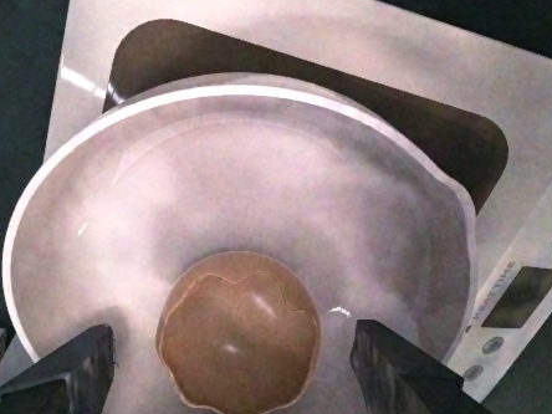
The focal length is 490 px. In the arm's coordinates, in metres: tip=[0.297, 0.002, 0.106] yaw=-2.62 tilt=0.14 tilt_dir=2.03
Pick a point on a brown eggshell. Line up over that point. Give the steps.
Brown eggshell: pixel (264, 348)
Where the gripper would land: (234, 292)
Error right in the picture ≈ 0.009 m
Error up in the picture ≈ -0.016 m
Picture right, in the arm's axes = (cos(yaw), sin(yaw)) = (cos(-2.62), sin(-2.62)) = (-0.867, -0.498)
Picture up, in the arm's axes = (-sin(yaw), cos(yaw)) = (0.498, -0.867)
Move = error right × picture right + error up × picture up = 0.009 × (-0.867, -0.498) + (-0.016) × (0.498, -0.867) = (-0.016, 0.009) m
Target = tip + move = (0.297, 0.002) + (-0.016, 0.009) = (0.281, 0.011) m
Length of the move = √((-0.016)² + 0.009²) = 0.018 m
Lined up already (within 0.02 m)? 0.018 < 0.02, so yes
